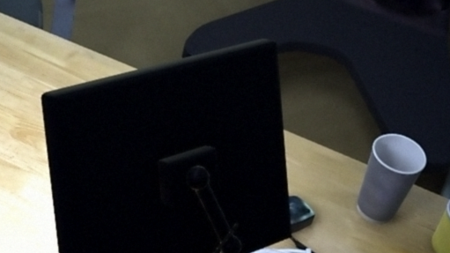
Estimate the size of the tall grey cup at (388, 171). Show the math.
Physical size ≈ 15.1 cm
Edges: (361, 216), (409, 138)
Size in pixels = √((409 − 361)² + (216 − 138)²) = 92 px
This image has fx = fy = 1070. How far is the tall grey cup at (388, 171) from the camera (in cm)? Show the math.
Distance from the camera = focal length × physical size / size in pixels = 1070 × 15.1 / 92 = 175.6 cm
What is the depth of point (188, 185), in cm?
116.5
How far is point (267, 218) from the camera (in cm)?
126.6
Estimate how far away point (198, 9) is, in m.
3.27
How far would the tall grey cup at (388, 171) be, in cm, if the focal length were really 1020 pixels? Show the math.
Distance from the camera = focal length × physical size / size in pixels = 1020 × 15.1 / 92 = 167.4 cm
